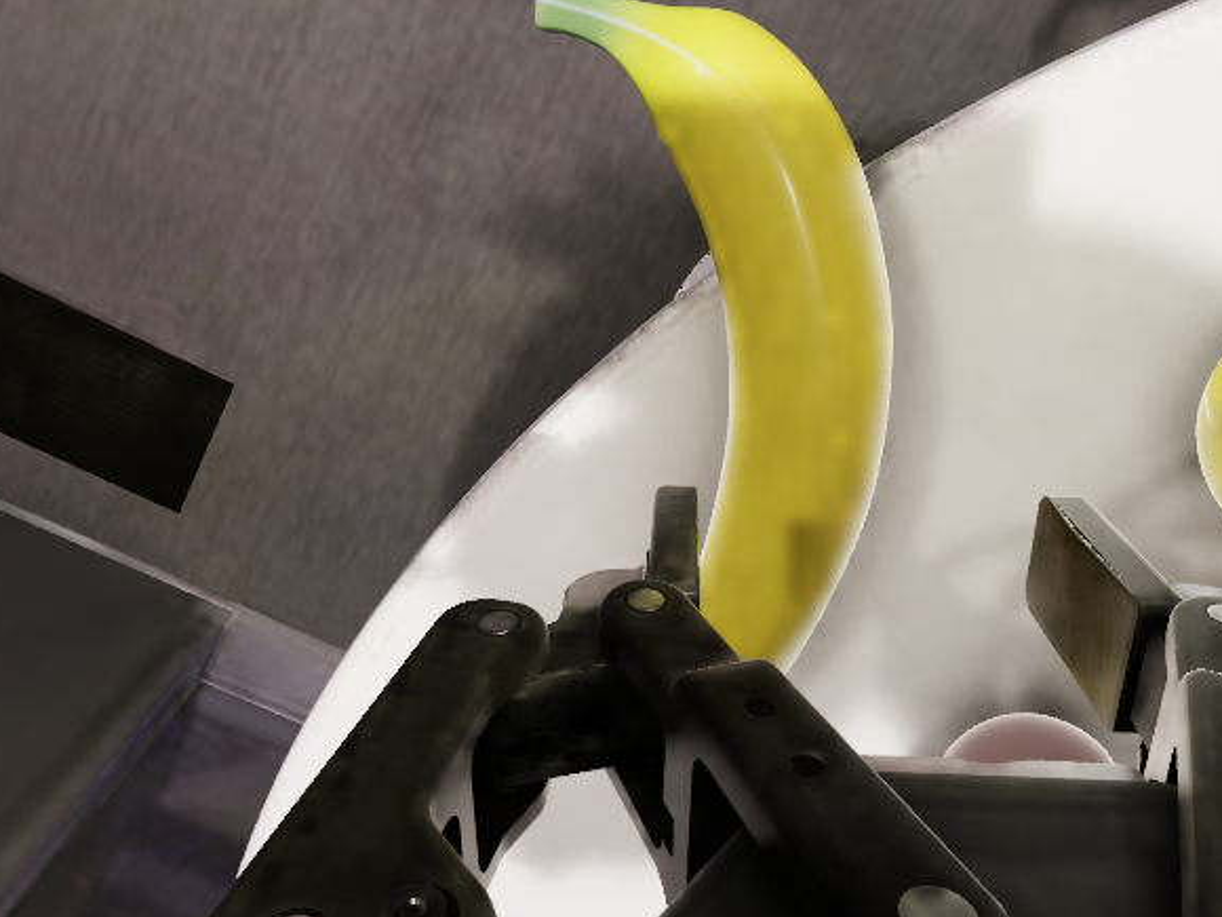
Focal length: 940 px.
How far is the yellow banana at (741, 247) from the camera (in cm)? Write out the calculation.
Actual span ≈ 12.9 cm
Edges: (674, 6), (836, 584)
Span in pixels = √((836 − 674)² + (584 − 6)²) = 600 px
Depth = focal length × actual span / span in pixels = 940 × 12.9 / 600 = 20.2 cm
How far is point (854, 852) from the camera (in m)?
0.076
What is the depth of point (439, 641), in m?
0.112
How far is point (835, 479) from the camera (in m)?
0.201
